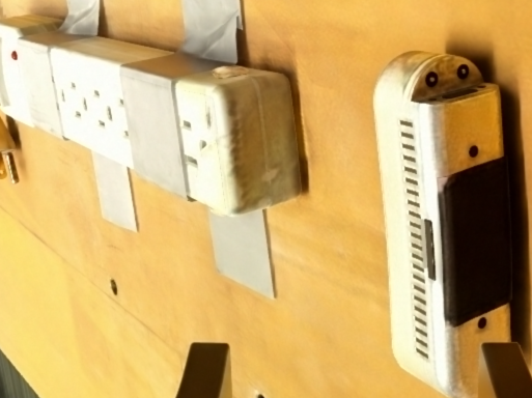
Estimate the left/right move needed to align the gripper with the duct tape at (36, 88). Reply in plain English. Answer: From here, 5.6 in left.
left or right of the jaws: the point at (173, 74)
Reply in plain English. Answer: Left for the point at (173, 74).
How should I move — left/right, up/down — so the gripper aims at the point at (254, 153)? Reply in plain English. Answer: Adjust 1.1 in left and 0.2 in up.
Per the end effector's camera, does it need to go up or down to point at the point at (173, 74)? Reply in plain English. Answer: Up, as the camera sees it.
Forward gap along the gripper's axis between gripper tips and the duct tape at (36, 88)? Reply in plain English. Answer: 11.3 in ahead.
